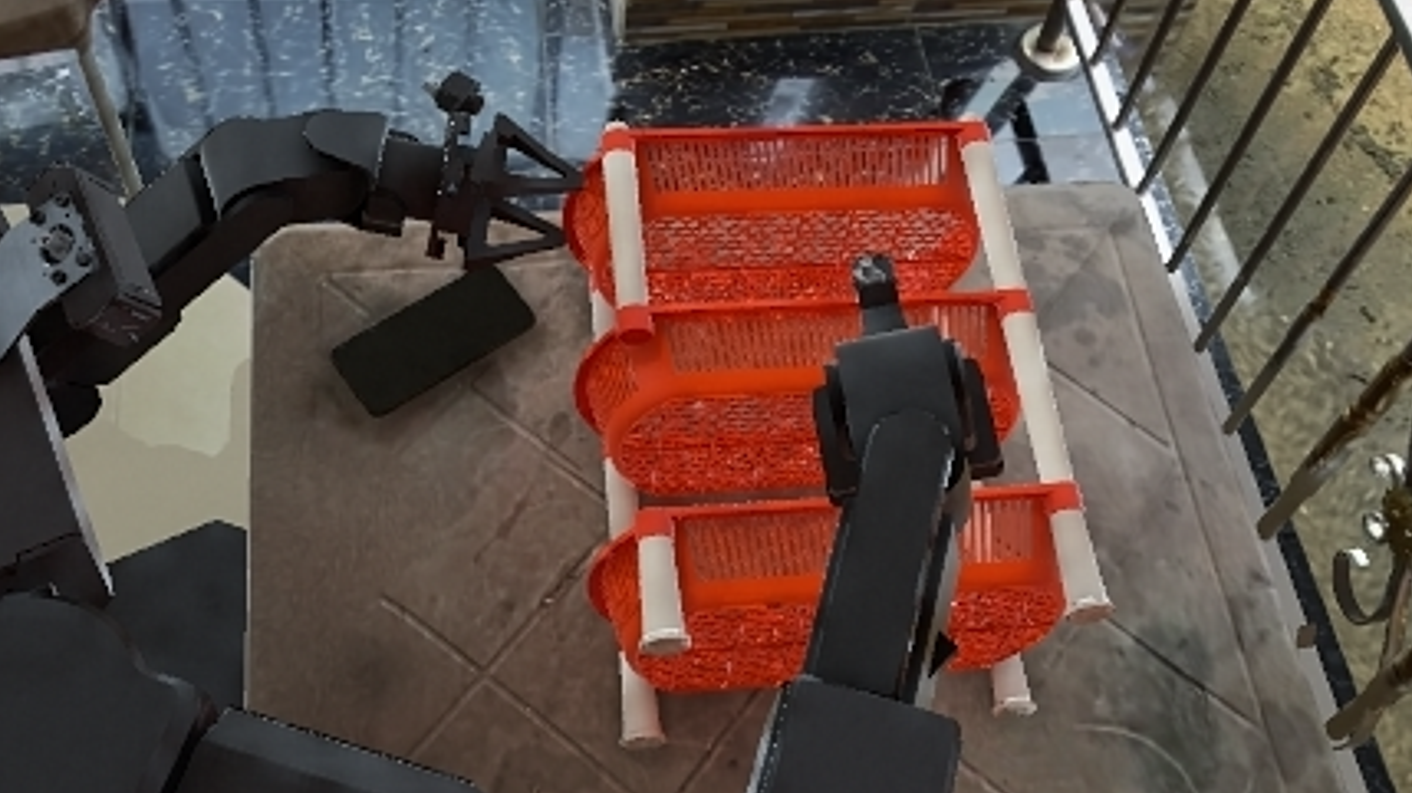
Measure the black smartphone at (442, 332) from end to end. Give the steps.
Real size ≈ 16.3 cm
Edge pixels: (348, 388), (516, 289)
Apparent size = √((516 - 348)² + (388 - 289)²) = 195 px
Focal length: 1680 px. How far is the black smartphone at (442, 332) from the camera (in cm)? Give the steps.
Depth = focal length · real size / apparent size = 1680 · 16.3 / 195 = 140.4 cm
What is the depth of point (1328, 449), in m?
1.796
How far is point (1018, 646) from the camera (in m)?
1.254
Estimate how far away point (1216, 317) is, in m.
2.047
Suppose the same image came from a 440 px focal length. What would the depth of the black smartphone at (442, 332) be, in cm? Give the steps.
Depth = focal length · real size / apparent size = 440 · 16.3 / 195 = 36.8 cm
